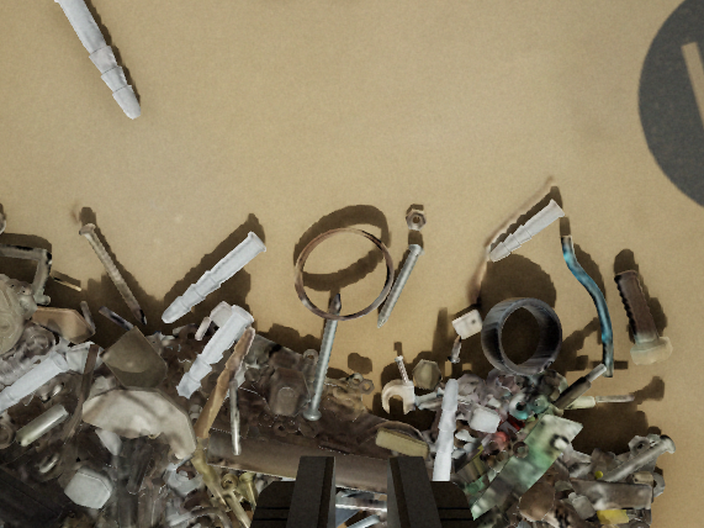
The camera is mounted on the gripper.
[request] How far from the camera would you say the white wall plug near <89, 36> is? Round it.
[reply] 24 centimeters.
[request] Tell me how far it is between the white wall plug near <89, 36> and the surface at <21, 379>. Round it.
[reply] 10 centimeters.
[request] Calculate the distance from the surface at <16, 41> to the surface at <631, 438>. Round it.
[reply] 22 centimeters.
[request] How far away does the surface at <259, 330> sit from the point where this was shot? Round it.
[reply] 26 centimeters.
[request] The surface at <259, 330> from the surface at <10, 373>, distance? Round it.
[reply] 7 centimeters.
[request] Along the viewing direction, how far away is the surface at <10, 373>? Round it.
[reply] 25 centimeters.
